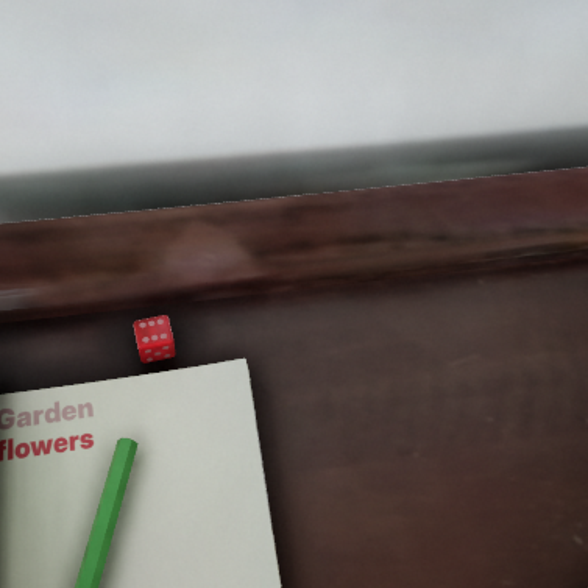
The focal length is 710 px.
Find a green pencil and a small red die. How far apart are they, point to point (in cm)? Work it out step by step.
Green pencil: pixel (119, 464), depth ~ 25.5 cm
Small red die: pixel (159, 331), depth ~ 28.4 cm
Gap in the image plane ~ 4.7 cm
Depth gap = 28.4 - 25.5 = 2.9 cm
Straight-line distance = sqrt(gap in the image plane**2 + depth gap**2) = sqrt(4.7**2 + 2.9**2) = 5.5 cm
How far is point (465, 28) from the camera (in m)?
0.292
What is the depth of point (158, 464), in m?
0.262
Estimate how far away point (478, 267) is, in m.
0.324
